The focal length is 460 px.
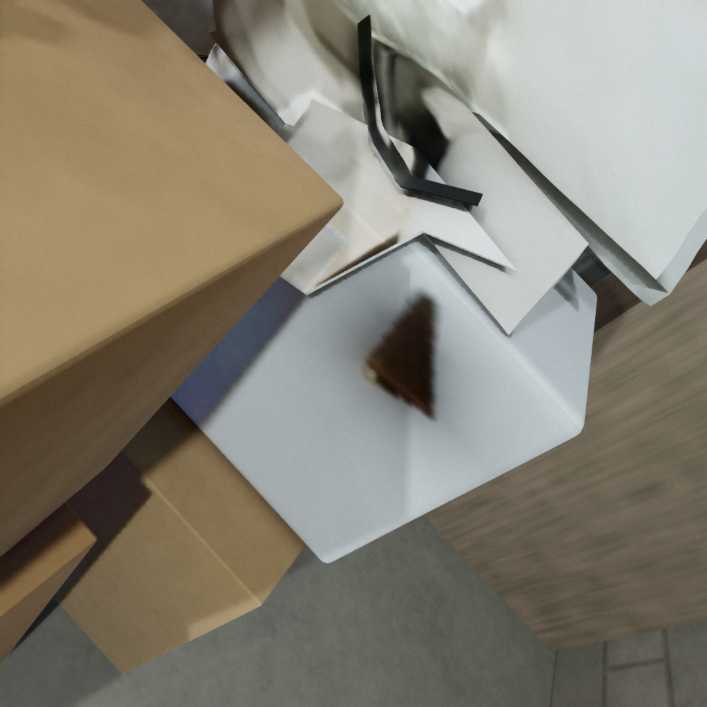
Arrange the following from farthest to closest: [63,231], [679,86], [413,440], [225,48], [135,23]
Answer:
[413,440]
[225,48]
[679,86]
[135,23]
[63,231]

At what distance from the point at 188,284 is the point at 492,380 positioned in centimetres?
31.4

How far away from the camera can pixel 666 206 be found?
351 millimetres

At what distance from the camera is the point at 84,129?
0.163m

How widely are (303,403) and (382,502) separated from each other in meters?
0.145

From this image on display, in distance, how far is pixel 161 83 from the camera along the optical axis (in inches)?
8.26

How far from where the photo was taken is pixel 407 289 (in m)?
0.409

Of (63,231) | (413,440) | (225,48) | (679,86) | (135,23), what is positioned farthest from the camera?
(413,440)

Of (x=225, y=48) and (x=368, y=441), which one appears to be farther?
(x=368, y=441)

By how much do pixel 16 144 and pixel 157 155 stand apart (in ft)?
0.158

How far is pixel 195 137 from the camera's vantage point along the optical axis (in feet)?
0.660

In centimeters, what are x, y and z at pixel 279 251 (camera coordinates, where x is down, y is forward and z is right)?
(-4.7, 21.5, -3.4)

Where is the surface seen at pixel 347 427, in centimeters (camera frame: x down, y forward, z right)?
(8.0, 50.7, -0.6)

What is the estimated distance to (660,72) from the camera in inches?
12.62

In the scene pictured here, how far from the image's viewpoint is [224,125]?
0.223 meters

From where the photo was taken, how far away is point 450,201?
0.356 metres

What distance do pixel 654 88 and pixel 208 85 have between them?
0.992 ft

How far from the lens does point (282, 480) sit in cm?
59.9

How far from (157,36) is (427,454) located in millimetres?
396

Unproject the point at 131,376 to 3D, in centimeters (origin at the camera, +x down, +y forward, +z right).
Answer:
(0.9, 18.6, -8.9)

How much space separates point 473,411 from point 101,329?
1.174 feet

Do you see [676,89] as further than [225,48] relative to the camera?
No
